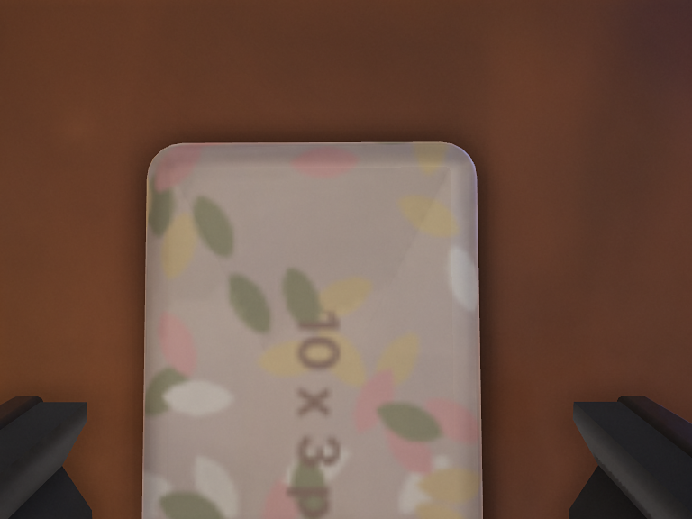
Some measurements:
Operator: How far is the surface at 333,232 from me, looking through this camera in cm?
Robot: 10.9cm.
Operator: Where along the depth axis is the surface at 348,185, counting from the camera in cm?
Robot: 11.0cm.
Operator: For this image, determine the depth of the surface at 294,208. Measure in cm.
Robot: 10.9cm.
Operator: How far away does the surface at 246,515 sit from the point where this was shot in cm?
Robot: 10.6cm.
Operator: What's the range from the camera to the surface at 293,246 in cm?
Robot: 10.9cm.
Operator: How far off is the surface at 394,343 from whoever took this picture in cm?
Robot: 10.8cm.
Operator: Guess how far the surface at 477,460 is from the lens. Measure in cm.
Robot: 10.9cm.
